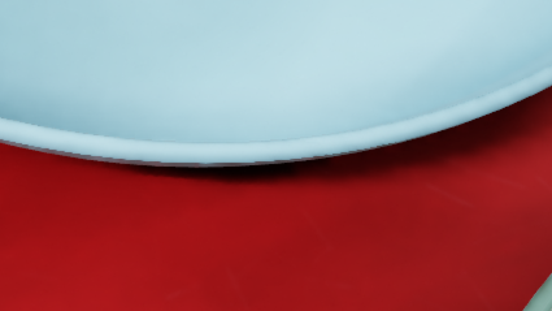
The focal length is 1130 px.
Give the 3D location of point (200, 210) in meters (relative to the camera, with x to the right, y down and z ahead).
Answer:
(-0.010, 0.007, 0.147)

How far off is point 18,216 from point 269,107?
0.04 metres

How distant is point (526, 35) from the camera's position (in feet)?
0.52

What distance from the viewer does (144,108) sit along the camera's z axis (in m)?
0.15

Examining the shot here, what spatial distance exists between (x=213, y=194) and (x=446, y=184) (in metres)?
0.03

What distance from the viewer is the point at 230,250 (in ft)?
0.48

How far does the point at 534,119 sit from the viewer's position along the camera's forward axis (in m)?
0.16

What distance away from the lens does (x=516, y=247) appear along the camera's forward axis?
153 mm

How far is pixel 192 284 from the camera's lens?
144 mm

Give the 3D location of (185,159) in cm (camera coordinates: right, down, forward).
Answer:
(-1.0, 0.0, 12.5)

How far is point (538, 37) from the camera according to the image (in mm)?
157

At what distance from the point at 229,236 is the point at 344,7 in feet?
0.12

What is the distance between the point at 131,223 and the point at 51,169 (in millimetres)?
13

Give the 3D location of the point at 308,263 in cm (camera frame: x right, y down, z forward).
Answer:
(0.4, 1.4, 14.7)

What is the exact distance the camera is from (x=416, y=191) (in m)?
0.15

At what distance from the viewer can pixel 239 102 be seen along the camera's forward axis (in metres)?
0.15

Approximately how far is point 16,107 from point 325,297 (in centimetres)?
4.6
